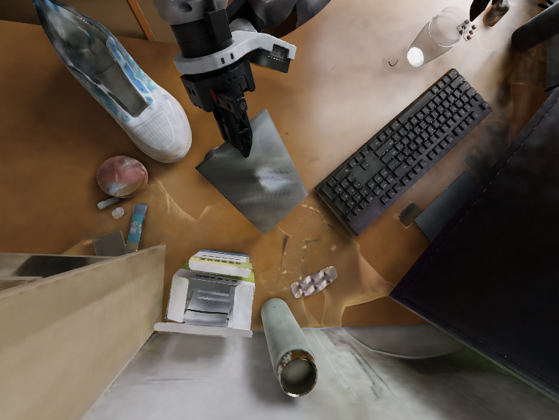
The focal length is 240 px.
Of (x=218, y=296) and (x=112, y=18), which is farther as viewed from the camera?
(x=112, y=18)

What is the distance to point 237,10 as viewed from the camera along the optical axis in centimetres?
55.0

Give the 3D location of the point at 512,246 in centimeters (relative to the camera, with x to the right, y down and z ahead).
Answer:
(31.9, 5.1, 33.4)

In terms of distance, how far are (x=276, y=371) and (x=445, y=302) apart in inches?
9.89

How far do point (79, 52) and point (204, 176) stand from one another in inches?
14.51

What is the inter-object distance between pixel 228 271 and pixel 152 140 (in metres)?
0.257

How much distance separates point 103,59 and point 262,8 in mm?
341

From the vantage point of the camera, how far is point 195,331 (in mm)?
323

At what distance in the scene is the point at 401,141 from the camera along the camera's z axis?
521 millimetres

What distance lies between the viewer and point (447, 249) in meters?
0.399

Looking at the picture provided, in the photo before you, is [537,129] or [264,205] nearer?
[264,205]

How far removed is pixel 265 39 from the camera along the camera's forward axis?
0.230 m

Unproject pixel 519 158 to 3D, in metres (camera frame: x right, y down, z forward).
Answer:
(0.421, -0.090, 0.427)

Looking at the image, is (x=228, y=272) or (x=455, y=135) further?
(x=455, y=135)

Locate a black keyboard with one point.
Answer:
(464, 109)

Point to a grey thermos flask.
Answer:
[284,353]

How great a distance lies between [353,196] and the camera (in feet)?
1.632

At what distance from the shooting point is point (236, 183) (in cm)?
32.0

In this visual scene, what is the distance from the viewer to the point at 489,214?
39.1 cm

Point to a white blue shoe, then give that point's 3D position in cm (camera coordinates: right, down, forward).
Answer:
[129, 91], at (-26.1, -20.6, 42.5)

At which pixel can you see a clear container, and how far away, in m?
(418, 56), 0.519 m

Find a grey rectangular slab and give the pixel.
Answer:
(268, 196)
